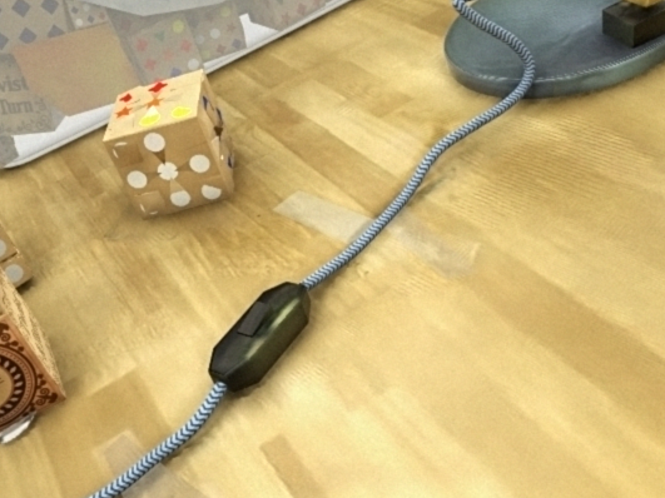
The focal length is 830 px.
Which has the larger depth value, the lamp cord switch at (276,315) or the wooden cube at (160,154)?
(A) the lamp cord switch
(B) the wooden cube
B
Tell me how far into the scene the desk lamp at (516,24) sits, measured from the camera.
(A) 52.2 cm
(B) 34.6 cm
A
Estimate how far from the lens point (407,36) is.
(A) 58.3 cm
(B) 266.2 cm
(C) 124.5 cm
A
Work out how far the desk lamp at (516,24) is from the lamp cord switch at (276,315).
(A) 121.9 cm
(B) 26.5 cm
(C) 56.9 cm
(D) 12.4 cm
B
How much distance lies between the wooden cube at (160,154) and point (11,353), point to point?
(A) 7.6 cm
(B) 15.3 cm
B
Compare the depth of point (507,224) and point (44,295). Which is farther?
(A) point (507,224)
(B) point (44,295)
B
Estimate depth: point (179,199).
(A) 75.6 cm
(B) 19.2 cm
(C) 47.9 cm
(D) 30.3 cm
C
